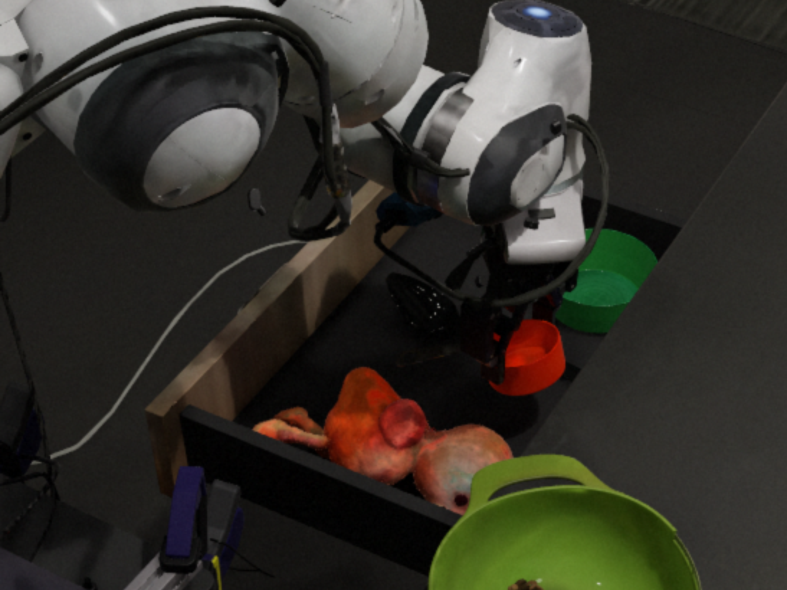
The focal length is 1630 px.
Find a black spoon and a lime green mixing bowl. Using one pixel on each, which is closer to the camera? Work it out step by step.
Black spoon: pixel (440, 317), depth ≈ 161.4 cm
Lime green mixing bowl: pixel (556, 550), depth ≈ 119.6 cm
Comparison: 119.6 < 161.4
Closer: lime green mixing bowl
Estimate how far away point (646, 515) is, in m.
1.157
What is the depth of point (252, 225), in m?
2.957
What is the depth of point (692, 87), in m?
3.335
